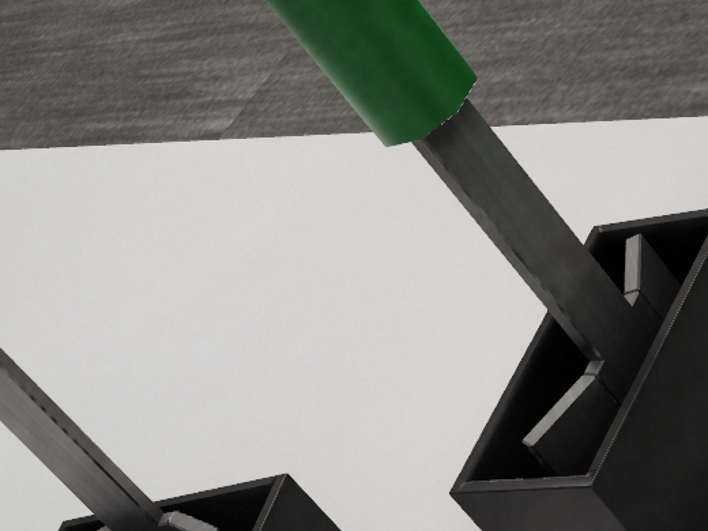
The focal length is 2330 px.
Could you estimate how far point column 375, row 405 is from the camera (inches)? 16.5
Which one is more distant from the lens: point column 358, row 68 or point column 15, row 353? point column 15, row 353
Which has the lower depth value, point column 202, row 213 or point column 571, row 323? point column 571, row 323
